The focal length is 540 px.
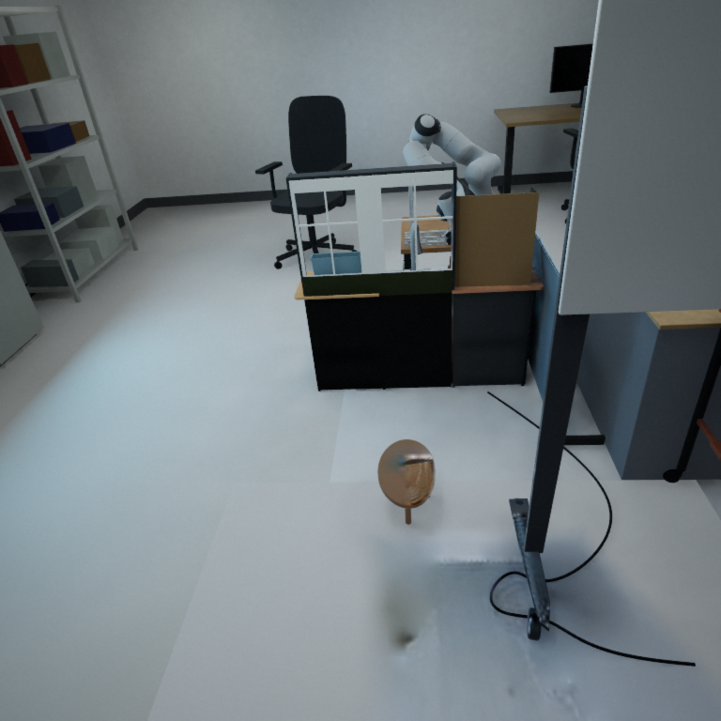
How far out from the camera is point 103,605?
180.1cm

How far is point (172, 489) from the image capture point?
7.313 ft

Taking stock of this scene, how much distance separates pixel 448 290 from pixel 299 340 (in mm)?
1108

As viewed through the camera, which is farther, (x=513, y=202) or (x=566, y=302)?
(x=513, y=202)

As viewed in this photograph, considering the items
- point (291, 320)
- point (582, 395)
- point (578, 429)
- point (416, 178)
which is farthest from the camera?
point (291, 320)

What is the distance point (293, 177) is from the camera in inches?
85.05

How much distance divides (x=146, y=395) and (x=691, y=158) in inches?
100.67

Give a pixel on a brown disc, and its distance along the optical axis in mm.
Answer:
(414,464), 1970 mm

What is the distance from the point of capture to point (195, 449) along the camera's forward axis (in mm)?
2431

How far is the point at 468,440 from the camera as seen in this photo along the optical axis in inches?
91.79

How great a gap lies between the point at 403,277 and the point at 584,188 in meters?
1.279

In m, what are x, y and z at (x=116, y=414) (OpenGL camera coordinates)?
(-1.216, -0.269, -2.704)

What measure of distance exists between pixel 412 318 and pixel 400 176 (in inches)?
25.17

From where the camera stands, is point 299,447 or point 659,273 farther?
point 299,447

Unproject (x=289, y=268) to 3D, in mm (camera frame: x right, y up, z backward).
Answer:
(-537, 693, -4103)

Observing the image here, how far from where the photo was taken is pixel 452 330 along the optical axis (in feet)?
8.387

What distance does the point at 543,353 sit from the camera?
2.416 meters

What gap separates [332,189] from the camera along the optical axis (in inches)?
85.44
